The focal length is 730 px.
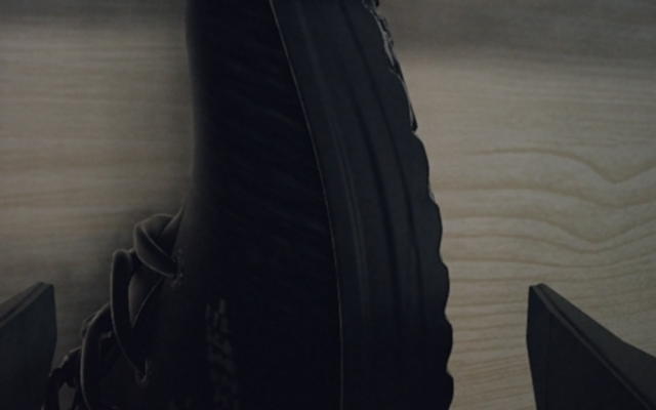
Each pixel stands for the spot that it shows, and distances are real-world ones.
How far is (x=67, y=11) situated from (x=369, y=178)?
105 millimetres

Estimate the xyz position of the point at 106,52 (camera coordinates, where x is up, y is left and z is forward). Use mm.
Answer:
(41, 60, 196)

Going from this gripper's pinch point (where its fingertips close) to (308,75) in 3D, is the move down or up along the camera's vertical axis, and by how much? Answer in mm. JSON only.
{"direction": "up", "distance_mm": 51}

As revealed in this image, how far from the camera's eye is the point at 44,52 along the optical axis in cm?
19.1

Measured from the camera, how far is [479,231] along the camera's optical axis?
0.26 metres

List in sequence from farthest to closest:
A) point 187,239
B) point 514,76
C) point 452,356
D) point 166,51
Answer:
point 452,356 → point 514,76 → point 166,51 → point 187,239

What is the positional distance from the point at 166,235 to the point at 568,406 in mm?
109

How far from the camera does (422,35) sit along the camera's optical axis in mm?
225

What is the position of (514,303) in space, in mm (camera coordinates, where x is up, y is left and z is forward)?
(-37, -70, 275)

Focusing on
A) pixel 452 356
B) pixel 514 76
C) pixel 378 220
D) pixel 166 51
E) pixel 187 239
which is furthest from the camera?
pixel 452 356

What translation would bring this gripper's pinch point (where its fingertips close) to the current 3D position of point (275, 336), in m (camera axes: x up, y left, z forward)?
(0.002, 0.004, 0.007)

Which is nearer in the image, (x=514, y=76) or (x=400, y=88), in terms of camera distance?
(x=400, y=88)

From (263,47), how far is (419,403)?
0.07 metres

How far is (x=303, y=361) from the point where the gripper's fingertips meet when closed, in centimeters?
0.7

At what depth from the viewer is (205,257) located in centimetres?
15.0

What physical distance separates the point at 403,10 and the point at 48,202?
4.64 inches

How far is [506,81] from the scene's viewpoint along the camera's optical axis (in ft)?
0.79

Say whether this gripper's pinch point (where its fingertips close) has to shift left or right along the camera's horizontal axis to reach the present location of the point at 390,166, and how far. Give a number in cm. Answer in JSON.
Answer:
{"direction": "right", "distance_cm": 1.8}

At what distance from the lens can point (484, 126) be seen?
24.4 cm

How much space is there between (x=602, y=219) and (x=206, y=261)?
0.18 metres

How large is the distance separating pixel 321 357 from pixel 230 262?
0.03 metres

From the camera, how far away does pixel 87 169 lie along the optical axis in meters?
0.20

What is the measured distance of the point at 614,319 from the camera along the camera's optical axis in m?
0.30

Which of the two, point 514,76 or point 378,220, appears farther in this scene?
point 514,76

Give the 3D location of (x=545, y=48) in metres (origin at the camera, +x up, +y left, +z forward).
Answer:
(0.052, -0.072, 0.242)

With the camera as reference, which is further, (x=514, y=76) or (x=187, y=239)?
(x=514, y=76)

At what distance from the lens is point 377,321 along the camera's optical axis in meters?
0.13
